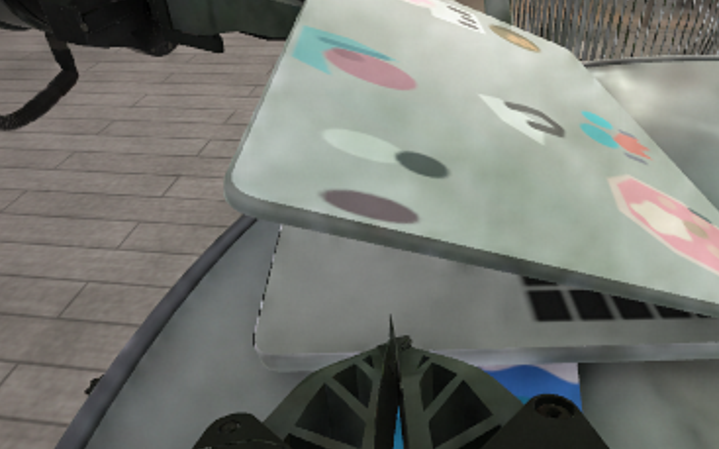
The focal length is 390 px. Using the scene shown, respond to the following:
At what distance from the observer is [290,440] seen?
0.064 metres

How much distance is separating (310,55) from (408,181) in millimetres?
80

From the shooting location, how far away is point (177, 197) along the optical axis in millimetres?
1605

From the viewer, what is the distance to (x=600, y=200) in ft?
0.491

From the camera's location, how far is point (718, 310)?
0.116 meters

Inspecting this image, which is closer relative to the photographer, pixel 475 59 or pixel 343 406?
pixel 343 406

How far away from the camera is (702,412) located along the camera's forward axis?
127 mm

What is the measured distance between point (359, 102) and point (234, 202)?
0.239 ft

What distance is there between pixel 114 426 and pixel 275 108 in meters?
0.138

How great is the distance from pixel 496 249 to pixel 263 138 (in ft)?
0.239

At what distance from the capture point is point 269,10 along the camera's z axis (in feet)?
0.779

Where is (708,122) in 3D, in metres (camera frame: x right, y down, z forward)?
(0.276, -0.078, 0.287)

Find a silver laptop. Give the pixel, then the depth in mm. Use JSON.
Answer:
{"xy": [549, 206], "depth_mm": 135}

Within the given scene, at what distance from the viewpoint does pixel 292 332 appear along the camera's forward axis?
0.488ft

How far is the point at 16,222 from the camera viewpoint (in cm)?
159.1

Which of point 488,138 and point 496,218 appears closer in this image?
point 496,218

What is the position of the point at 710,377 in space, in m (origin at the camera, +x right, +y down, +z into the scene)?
(0.147, 0.064, 0.137)

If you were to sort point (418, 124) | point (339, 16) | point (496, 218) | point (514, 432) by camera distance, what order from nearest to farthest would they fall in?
point (514, 432)
point (496, 218)
point (418, 124)
point (339, 16)
